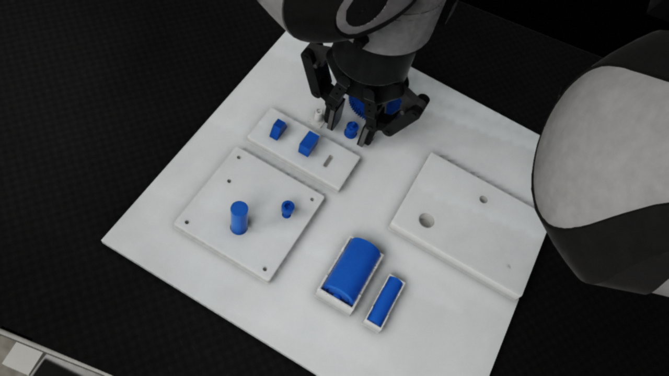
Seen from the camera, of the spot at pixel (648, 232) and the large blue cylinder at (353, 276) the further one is the large blue cylinder at (353, 276).
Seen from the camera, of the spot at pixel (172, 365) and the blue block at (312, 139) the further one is the blue block at (312, 139).
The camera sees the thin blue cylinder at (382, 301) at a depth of 52.8 cm.
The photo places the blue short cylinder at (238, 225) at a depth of 52.7 cm.
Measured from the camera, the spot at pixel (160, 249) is 53.4 cm away.
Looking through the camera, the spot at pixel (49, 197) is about 54.8 cm away.
